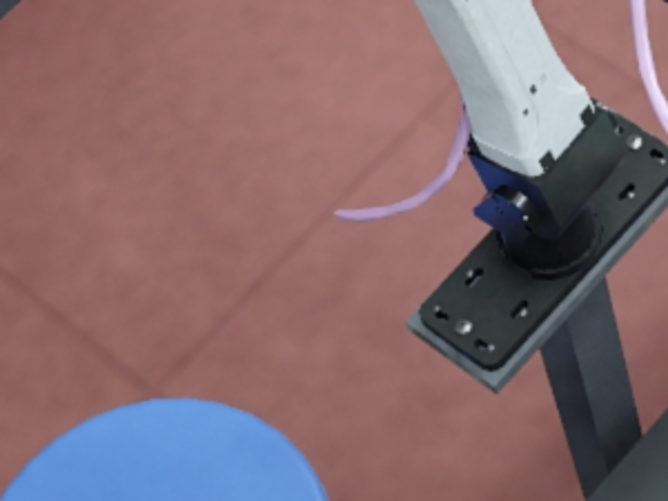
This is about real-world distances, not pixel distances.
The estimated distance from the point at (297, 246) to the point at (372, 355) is 0.17 m.
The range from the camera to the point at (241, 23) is 2.62 m.
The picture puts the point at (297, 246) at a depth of 2.45 m.
